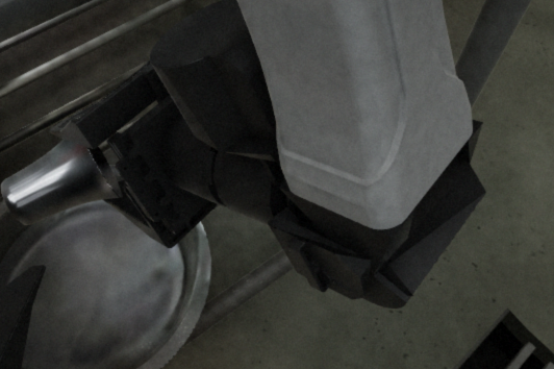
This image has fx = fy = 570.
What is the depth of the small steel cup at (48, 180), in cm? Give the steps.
True span ≈ 8.3 cm
Edges: (2, 194), (109, 164)
Span in pixels = sqrt((109 - 2)^2 + (194 - 164)^2) = 111 px
Distance = focal length * true span / span in pixels = 570 * 8.3 / 111 = 42.6 cm
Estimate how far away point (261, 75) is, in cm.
23.2
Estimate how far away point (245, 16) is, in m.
0.186
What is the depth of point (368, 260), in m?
0.228
